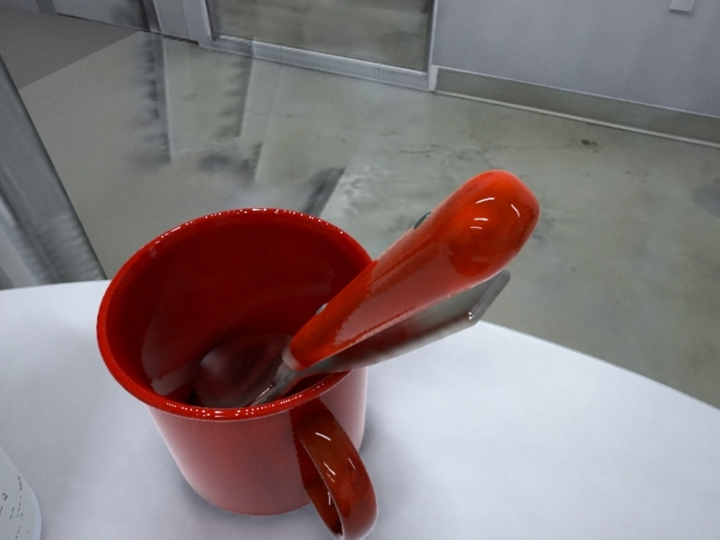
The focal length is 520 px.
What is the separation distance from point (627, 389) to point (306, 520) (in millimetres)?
152

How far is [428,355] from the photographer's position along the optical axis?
0.805 ft

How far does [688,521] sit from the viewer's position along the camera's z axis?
0.629ft

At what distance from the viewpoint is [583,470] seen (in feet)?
0.675

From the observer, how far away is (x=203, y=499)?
197mm

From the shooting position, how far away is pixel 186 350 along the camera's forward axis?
214mm

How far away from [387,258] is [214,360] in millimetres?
158

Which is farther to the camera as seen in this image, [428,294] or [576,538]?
[576,538]

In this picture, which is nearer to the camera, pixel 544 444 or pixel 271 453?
pixel 271 453

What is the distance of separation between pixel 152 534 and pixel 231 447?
0.069 metres

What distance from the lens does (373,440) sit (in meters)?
0.214

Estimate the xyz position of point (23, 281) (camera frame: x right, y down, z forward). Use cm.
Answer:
(-37.9, 1.3, 58.2)

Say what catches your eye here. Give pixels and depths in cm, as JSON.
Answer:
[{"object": "red-handled utensil", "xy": [430, 273], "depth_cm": 7.4}]

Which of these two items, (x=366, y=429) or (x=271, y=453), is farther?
(x=366, y=429)

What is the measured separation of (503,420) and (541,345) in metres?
0.048

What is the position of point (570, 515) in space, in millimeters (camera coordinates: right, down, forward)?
(79, 92, 193)

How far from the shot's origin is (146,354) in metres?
0.183

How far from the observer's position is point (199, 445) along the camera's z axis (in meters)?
0.154
